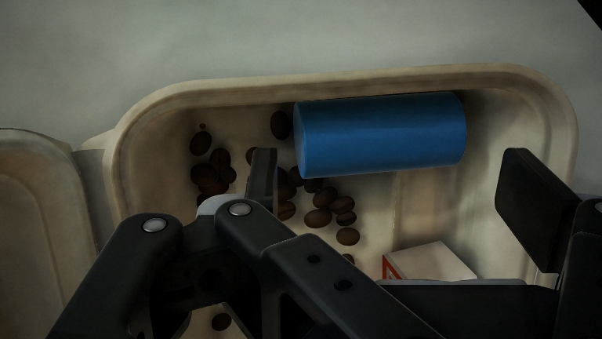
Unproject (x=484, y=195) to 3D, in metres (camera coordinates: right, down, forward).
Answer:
(0.075, 0.010, 0.212)

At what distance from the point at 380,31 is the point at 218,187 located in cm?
8.7

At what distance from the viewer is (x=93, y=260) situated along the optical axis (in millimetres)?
162

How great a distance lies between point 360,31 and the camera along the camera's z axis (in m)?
0.196

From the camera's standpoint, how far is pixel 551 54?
212mm

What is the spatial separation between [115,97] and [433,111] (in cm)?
11.7

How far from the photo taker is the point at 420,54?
20.3 centimetres

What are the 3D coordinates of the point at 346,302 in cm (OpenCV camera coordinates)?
(0.7, 2.1, 8.2)

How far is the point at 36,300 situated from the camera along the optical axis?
0.169 meters

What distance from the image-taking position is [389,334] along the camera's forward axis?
0.248 feet

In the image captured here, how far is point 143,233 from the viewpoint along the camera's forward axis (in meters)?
0.108

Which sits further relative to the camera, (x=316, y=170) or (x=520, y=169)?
(x=316, y=170)

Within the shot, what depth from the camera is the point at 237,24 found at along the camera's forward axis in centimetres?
18.7

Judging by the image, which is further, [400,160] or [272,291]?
[400,160]

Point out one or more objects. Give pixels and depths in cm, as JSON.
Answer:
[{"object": "blue block", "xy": [395, 121], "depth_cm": 18.2}, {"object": "bean", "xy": [218, 159], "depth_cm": 20.0}]

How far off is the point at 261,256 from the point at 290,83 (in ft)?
0.226

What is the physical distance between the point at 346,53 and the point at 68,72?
0.335ft

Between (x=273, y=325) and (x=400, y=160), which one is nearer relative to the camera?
(x=273, y=325)
